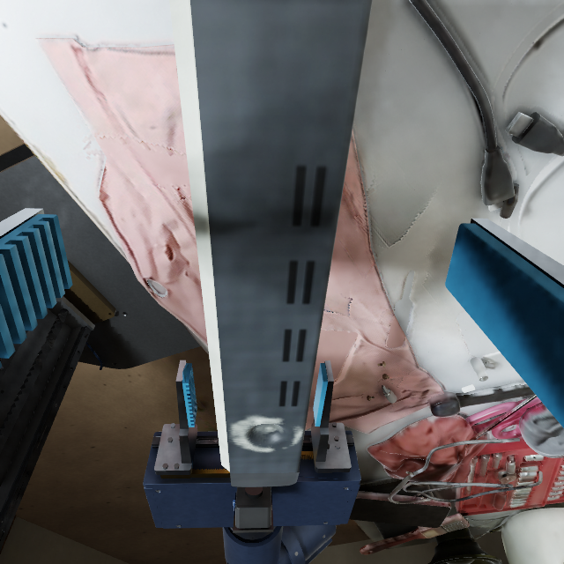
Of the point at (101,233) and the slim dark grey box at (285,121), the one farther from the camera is the point at (101,233).
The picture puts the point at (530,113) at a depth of 0.282 m.
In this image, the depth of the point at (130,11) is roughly 0.237 m.
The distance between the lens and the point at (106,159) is 0.295 m.
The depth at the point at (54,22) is 0.239 m.
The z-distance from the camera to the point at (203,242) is 0.102 m.
